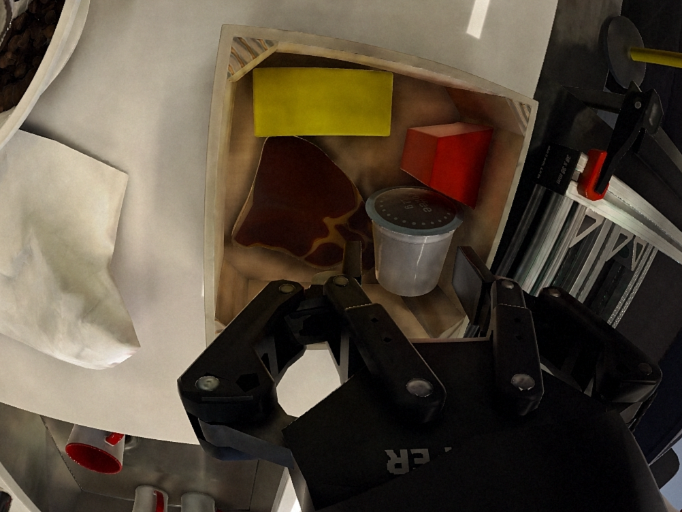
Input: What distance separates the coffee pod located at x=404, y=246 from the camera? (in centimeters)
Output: Somewhere near 16.5 centimeters.
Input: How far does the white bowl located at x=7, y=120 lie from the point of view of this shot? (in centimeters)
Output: I'd estimate 8.7 centimeters.
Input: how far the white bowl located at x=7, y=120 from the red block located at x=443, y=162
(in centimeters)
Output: About 19.2 centimeters, straight-line.
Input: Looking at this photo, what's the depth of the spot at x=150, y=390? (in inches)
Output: It's roughly 9.1 inches from the lens.
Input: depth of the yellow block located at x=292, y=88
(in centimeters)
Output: It's roughly 13.4 centimeters from the lens.
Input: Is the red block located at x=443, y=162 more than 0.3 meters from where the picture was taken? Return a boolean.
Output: False
